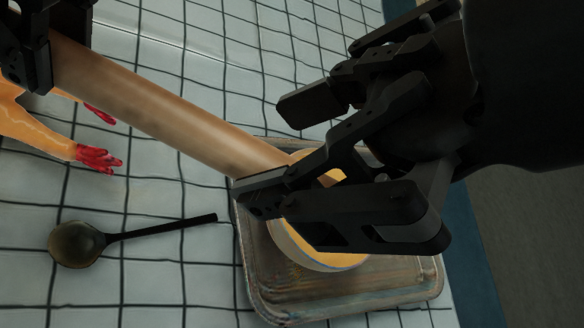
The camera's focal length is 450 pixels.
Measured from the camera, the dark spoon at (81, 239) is 13.2 in away.
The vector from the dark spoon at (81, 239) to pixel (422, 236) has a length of 11.0 in.
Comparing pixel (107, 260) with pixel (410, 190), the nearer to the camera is pixel (410, 190).
